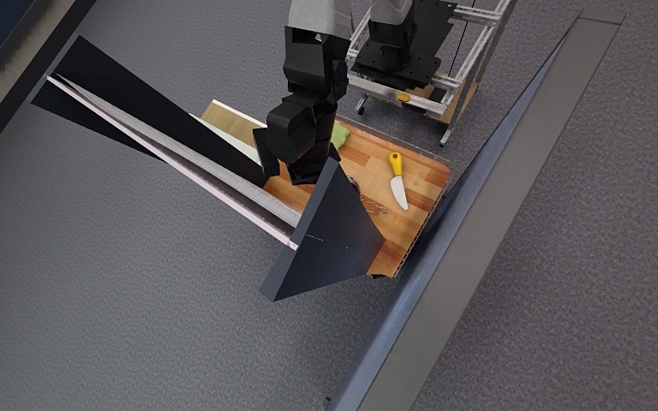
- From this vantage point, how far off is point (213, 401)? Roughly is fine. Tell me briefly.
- Around 114 cm.
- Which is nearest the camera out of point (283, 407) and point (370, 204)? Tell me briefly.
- Should be point (370, 204).
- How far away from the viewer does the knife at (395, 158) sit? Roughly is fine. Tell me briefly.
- It's about 53 cm away.
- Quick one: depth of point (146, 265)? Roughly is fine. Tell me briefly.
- 143 cm, roughly.
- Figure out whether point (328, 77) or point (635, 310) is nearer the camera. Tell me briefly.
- Point (328, 77), by the look of it.
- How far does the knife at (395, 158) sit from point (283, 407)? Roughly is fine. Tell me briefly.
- Best guess: 116 cm.
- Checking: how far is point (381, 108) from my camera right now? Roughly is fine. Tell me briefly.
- Its depth is about 126 cm.
